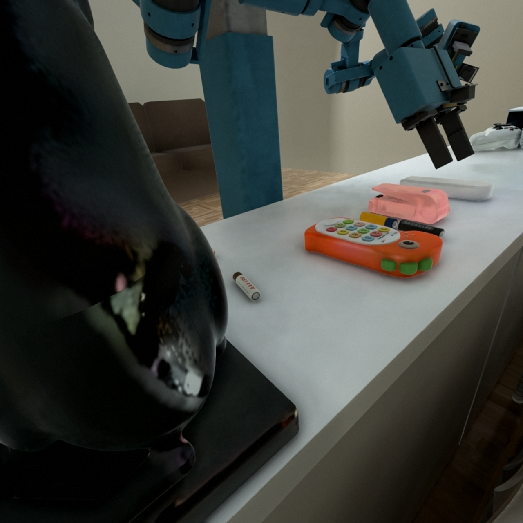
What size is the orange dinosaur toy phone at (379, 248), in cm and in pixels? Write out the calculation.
Physical span ≈ 13.2 cm
Endpoints: (304, 234), (439, 260)
Span in the image = √((439 − 304)² + (260 − 234)²) = 137 px
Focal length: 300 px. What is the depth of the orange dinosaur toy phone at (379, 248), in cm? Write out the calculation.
Distance from the camera = focal length × physical span ÷ span in the image = 300 × 13.2 ÷ 137 = 28.9 cm
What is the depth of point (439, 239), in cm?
28.3
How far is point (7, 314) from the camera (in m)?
0.080
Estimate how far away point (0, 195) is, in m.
0.082
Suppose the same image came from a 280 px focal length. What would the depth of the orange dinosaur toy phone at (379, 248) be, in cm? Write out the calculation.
Distance from the camera = focal length × physical span ÷ span in the image = 280 × 13.2 ÷ 137 = 27.0 cm
